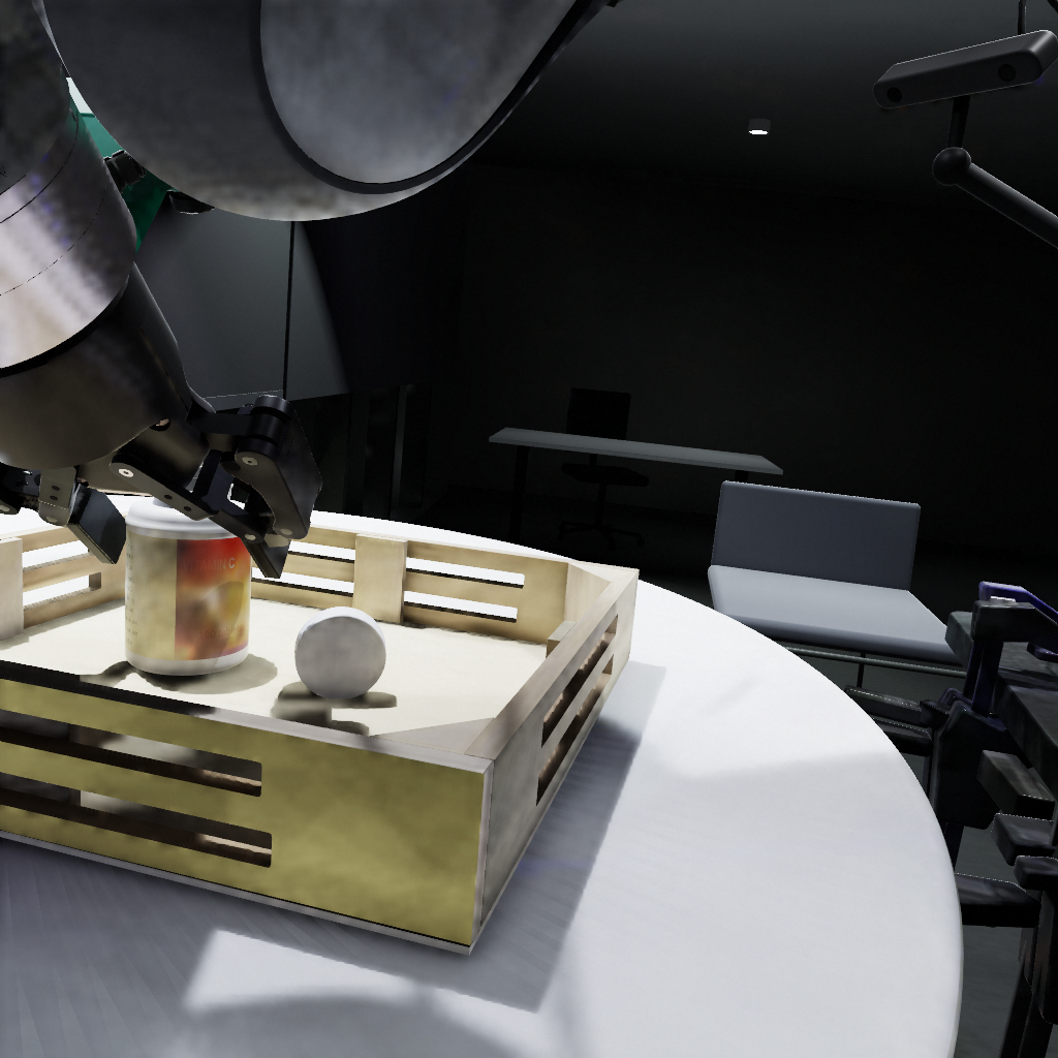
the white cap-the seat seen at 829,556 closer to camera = The white cap.
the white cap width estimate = 3.9 cm.
